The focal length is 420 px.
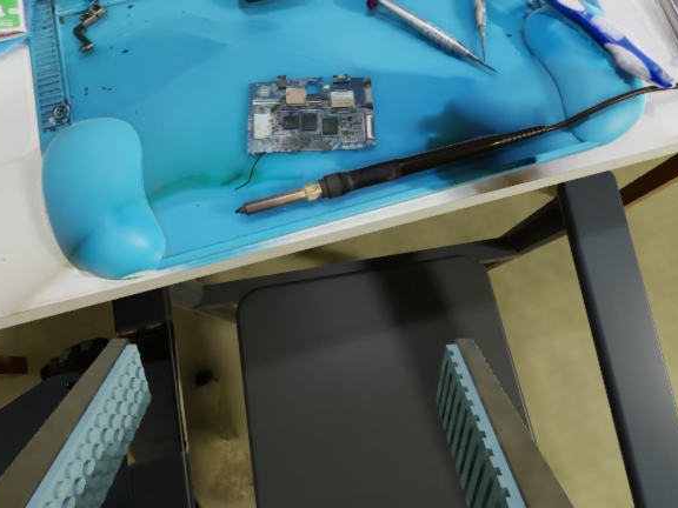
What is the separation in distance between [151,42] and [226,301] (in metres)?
0.34

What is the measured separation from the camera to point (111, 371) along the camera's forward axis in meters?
0.10

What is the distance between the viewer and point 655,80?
0.30 m

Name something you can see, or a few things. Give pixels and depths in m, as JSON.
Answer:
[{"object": "circuit board", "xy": [340, 114], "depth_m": 0.310}, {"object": "black soldering iron", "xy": [369, 173], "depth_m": 0.284}, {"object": "silver metal brush", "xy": [676, 21], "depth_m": 0.340}]

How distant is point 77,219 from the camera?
26.7cm

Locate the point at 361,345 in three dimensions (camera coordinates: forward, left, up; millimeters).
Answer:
(560, -30, -122)

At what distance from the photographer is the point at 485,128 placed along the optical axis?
0.31 metres

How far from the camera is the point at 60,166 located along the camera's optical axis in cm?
27.8

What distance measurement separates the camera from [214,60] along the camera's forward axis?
324 mm

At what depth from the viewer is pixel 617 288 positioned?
443mm

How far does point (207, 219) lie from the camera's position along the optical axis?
0.941 feet

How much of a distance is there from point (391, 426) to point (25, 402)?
59.7 cm

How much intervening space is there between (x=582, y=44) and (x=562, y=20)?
0.03m

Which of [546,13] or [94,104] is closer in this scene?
[94,104]

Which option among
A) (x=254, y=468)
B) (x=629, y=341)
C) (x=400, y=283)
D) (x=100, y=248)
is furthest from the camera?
(x=400, y=283)

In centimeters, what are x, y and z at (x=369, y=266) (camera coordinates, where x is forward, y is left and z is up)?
(59.8, -4.2, -1.8)

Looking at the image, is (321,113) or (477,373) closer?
(477,373)
